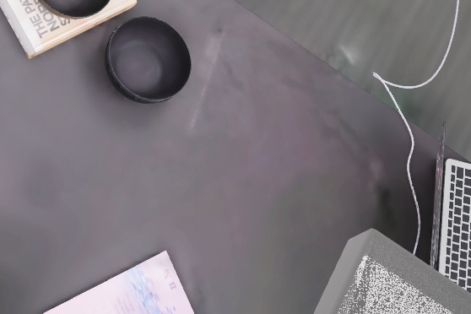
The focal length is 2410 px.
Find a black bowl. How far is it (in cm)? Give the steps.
Pixel: (156, 58)
Opposite edges: (129, 19), (168, 98)
Apparent size = sqrt((168 - 129)^2 + (98 - 19)^2) = 88 px
True size: about 17.1 cm
Distance from the camera = focal length * true size / apparent size = 2410 * 17.1 / 88 = 468.3 cm
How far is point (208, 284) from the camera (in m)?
4.57
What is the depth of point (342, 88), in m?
4.83
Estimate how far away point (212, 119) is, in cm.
470.2
